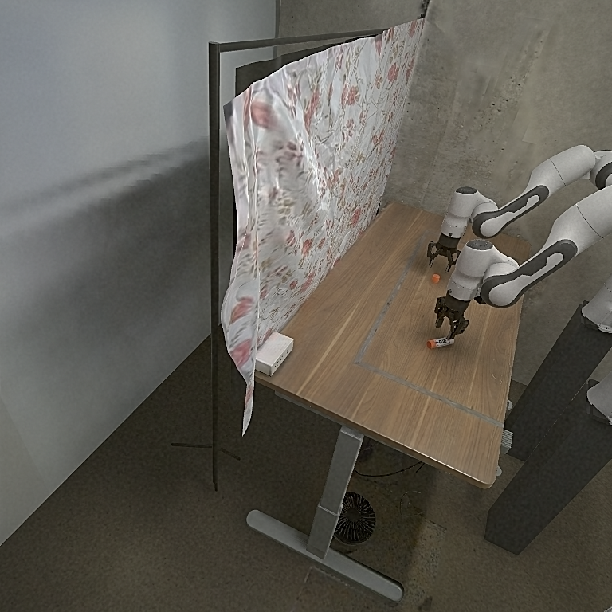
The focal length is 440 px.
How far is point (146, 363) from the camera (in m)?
2.162
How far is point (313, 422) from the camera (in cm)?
226.3
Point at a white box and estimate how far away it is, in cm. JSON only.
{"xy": [266, 358], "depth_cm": 130.9}
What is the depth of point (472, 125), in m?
2.056
